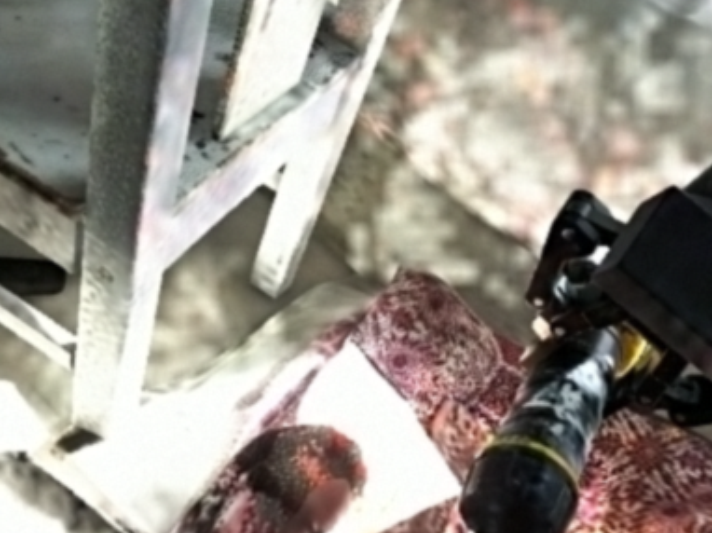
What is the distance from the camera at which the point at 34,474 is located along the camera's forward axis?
0.555 metres

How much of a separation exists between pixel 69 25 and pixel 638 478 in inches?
18.43

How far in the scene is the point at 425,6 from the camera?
2.292 ft

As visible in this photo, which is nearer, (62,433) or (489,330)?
(62,433)

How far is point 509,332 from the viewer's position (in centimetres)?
75.2

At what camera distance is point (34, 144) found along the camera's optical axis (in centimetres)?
41.3

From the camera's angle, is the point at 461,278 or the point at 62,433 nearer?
the point at 62,433

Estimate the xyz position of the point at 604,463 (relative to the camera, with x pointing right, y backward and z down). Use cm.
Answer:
(18.5, -59.3, 14.6)

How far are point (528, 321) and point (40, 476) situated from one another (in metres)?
0.419

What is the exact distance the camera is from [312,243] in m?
0.845

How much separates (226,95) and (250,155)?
60mm

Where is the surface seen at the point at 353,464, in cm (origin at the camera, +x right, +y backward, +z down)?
(-0.2, -50.6, 12.3)

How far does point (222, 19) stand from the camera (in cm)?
52.8

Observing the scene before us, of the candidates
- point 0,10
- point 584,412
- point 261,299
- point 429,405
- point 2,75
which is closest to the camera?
point 584,412

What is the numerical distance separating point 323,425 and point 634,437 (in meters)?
0.253

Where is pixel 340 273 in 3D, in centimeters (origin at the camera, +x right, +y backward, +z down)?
(-1.5, -82.0, 0.7)

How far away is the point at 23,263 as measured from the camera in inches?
26.71

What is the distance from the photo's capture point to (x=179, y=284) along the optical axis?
2.315ft

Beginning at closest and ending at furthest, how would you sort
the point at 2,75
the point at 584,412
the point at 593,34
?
the point at 584,412 < the point at 2,75 < the point at 593,34

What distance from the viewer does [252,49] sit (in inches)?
16.70

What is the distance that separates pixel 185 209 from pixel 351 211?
39.3 cm

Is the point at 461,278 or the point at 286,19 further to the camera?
the point at 461,278

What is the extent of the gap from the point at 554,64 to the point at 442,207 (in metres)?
0.177
